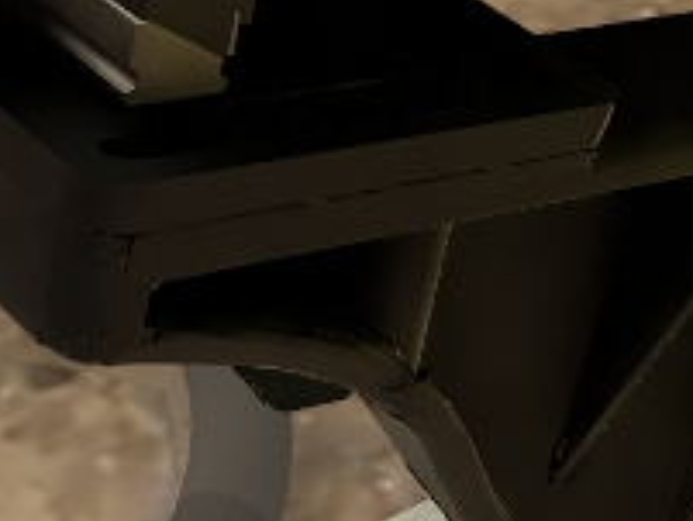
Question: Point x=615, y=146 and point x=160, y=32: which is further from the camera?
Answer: point x=615, y=146

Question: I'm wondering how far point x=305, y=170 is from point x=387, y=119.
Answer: 1.4 cm

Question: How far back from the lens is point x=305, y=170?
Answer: 19.0 cm

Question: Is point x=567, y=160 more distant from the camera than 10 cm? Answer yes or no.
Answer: yes

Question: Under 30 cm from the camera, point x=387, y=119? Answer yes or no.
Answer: yes

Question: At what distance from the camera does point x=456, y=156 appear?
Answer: 20.0 cm

